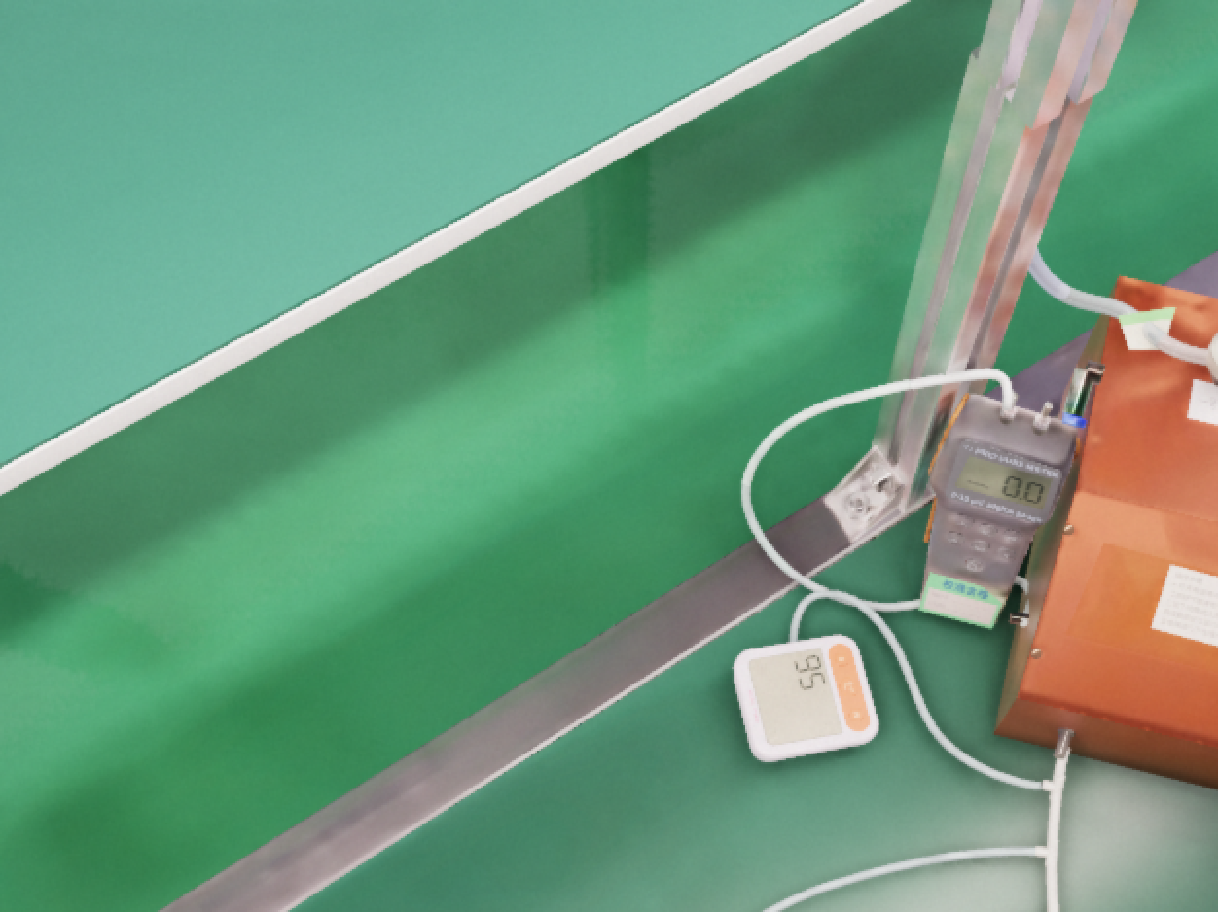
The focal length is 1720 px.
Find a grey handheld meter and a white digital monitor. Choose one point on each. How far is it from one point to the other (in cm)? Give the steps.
Grey handheld meter: at (1016, 469), depth ≈ 97.2 cm
White digital monitor: at (783, 718), depth ≈ 102.7 cm
Difference across the image ≈ 19.6 cm
Depth difference = 102.7 - 97.2 = 5.5 cm
Total distance = √(difference across the image² + depth difference²) = √(19.6² + 5.5²) = 20.4 cm
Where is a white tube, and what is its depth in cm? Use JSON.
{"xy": [967, 378], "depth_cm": 93.7}
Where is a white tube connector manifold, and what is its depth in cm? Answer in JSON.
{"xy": [1059, 771], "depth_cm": 101.3}
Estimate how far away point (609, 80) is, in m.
0.537
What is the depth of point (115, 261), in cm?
50.5
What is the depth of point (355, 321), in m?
1.152
